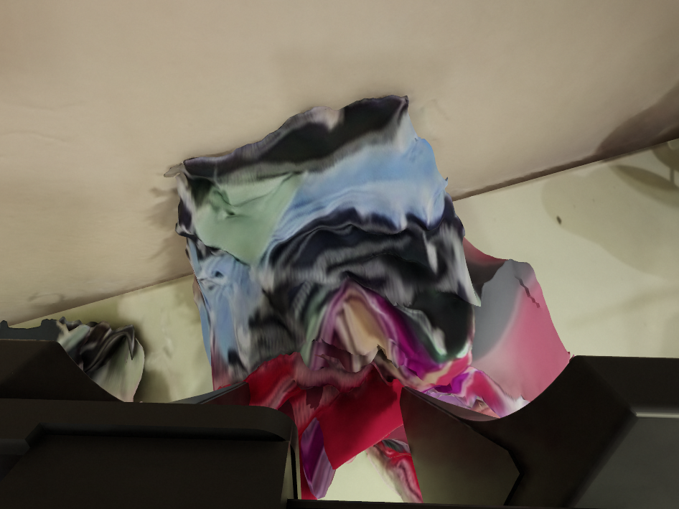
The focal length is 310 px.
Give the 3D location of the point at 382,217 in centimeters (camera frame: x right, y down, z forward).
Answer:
(2.4, -2.1, 17.6)

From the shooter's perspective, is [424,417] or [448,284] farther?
[448,284]

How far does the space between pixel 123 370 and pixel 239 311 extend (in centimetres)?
14.5

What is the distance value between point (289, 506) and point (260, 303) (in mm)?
146

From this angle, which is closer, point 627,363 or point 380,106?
point 627,363

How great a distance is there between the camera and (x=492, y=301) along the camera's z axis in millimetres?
172

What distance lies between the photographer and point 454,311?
0.17 metres

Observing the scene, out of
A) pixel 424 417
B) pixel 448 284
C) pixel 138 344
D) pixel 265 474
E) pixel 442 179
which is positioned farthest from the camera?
pixel 138 344

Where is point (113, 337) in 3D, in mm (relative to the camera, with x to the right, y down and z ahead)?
(-188, 68, 256)

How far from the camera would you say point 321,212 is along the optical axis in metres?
0.18

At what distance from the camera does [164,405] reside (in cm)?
3.8

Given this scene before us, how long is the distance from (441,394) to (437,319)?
1.86 inches

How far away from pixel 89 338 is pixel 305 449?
202 mm

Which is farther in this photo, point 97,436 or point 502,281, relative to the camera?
point 502,281

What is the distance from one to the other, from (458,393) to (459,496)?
8.7 cm

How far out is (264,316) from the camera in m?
0.17

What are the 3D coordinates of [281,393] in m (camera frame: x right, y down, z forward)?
(-0.029, 0.069, 0.155)

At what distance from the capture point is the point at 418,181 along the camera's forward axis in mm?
182

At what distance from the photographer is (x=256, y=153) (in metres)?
0.19

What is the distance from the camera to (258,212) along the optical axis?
18.4 centimetres

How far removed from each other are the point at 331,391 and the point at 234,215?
0.369ft

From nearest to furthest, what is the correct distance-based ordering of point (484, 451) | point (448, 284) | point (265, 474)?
point (265, 474)
point (484, 451)
point (448, 284)

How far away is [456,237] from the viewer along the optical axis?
0.18 meters
